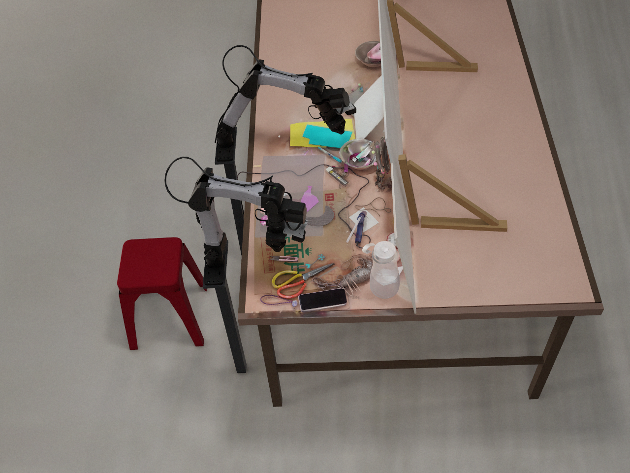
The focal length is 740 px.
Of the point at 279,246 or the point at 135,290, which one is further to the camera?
the point at 135,290

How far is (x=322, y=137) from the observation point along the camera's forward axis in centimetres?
311.3

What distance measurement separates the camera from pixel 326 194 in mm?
2918

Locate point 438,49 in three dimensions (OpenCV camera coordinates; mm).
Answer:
(577, -876, 3457)

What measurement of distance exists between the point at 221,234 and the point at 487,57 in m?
1.604

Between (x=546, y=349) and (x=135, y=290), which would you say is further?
(x=135, y=290)

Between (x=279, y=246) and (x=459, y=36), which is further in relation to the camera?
(x=459, y=36)

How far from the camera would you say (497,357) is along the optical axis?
2.991 m

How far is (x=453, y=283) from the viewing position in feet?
8.657

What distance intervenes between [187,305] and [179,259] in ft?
0.699

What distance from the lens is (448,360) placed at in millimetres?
2993

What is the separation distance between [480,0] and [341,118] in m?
1.314

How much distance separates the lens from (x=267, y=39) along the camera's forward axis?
11.656 feet

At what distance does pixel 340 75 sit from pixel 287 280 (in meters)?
1.149

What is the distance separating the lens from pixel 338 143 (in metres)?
3.089

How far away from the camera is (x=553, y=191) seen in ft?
9.465

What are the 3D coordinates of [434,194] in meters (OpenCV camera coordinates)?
(0.471, -0.165, 2.901)
